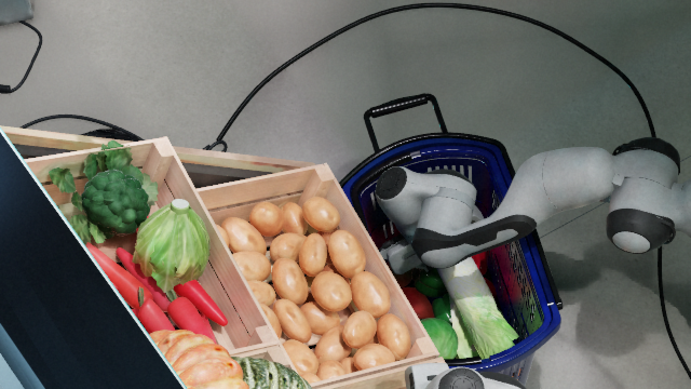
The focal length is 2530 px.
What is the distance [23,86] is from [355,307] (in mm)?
1096

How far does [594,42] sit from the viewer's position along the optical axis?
5.247m

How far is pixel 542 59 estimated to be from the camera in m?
5.234

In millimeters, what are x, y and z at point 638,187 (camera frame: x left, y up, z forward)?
(-514, 12, 4427)

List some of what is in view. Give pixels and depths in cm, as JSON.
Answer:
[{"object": "broccoli", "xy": [126, 206], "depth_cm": 412.8}, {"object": "brown potato", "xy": [315, 263], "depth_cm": 447.8}, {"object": "light green vegetable", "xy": [166, 232], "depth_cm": 409.3}]

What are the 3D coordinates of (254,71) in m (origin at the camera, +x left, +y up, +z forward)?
(0.190, 0.255, 5.258)

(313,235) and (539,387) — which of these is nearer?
(313,235)

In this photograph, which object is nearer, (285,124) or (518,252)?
(518,252)

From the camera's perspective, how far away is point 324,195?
4587 mm

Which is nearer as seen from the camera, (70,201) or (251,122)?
(70,201)

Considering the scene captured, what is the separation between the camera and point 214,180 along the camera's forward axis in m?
4.463

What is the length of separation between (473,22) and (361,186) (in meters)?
0.701

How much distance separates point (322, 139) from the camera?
16.973 feet

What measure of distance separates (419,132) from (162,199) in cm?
101.5

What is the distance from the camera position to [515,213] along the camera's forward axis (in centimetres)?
450.7

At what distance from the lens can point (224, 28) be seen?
209.14 inches

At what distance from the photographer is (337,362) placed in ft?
14.361

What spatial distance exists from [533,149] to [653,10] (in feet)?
1.368
